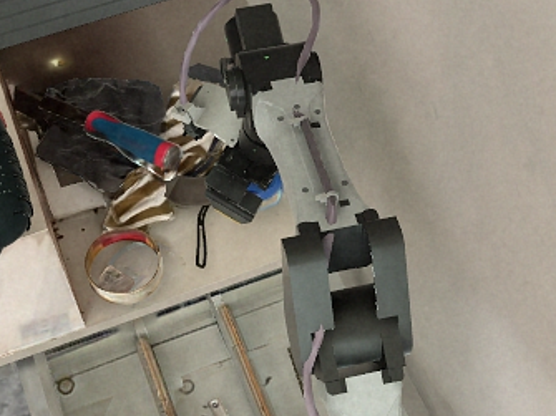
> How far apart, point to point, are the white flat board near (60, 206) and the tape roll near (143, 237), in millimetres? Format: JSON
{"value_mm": 108}
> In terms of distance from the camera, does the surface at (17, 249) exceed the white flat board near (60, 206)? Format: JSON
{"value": false}
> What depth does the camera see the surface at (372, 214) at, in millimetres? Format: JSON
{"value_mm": 753}
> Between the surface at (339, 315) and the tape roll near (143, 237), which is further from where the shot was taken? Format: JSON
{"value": "tape roll near (143, 237)"}
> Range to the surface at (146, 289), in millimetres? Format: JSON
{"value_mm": 1070}
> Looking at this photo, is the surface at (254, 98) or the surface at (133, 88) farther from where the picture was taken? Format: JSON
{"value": "surface at (133, 88)"}
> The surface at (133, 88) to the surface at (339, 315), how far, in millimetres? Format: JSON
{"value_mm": 529}
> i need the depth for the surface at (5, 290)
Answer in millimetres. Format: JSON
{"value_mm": 938}
